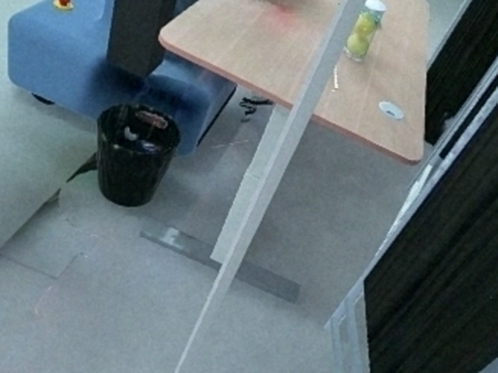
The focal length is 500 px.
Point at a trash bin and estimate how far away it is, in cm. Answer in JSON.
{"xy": [116, 174], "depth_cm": 157.5}
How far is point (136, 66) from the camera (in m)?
1.654
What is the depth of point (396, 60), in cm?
163.0
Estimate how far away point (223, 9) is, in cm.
138.2
